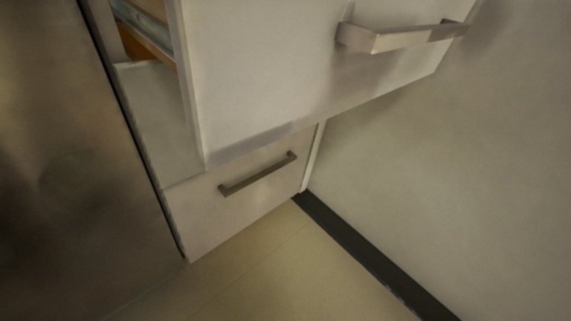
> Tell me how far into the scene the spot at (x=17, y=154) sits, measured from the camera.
~241mm
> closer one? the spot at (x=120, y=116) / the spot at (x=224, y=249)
the spot at (x=120, y=116)
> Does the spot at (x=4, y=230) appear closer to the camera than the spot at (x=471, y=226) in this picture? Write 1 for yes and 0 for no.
1
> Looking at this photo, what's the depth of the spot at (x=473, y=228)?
~493mm
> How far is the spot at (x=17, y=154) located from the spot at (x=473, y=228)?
~775mm
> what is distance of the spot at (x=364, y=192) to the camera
~685mm
